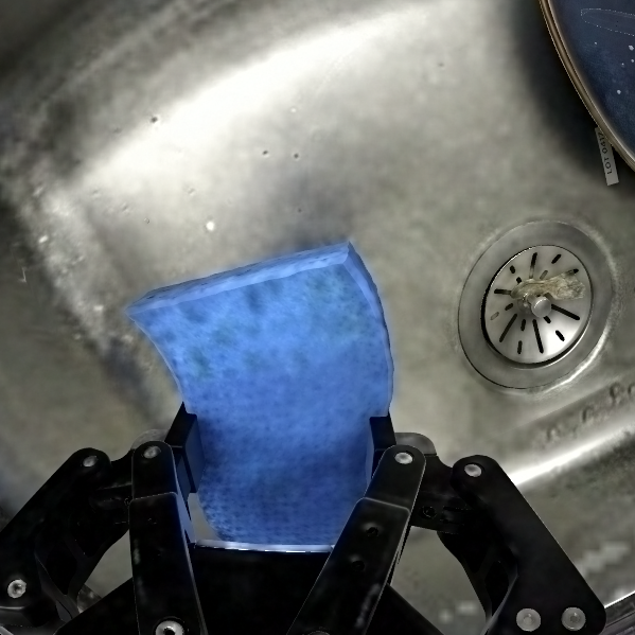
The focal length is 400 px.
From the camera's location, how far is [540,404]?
0.247m

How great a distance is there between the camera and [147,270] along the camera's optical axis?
218 millimetres

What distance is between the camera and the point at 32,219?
0.191m

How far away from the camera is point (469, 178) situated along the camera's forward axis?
19.6cm

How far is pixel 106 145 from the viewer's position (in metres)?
0.190

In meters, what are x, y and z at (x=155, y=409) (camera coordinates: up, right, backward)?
(-0.058, -0.105, -0.240)

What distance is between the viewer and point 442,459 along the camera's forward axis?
26.1cm

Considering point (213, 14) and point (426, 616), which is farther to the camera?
point (426, 616)

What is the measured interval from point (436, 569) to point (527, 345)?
0.550 feet

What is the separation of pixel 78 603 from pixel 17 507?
5.4cm

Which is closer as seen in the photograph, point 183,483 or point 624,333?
point 183,483

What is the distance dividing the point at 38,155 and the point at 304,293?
20.5 centimetres

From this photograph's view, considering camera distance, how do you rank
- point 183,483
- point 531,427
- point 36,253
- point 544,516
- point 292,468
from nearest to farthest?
point 183,483
point 292,468
point 36,253
point 544,516
point 531,427

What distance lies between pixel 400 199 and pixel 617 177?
0.142 m

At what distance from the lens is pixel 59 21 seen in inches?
5.33

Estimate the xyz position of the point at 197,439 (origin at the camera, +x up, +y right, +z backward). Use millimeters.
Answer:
(-39, -39, -121)

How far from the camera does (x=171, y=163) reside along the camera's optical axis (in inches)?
7.72
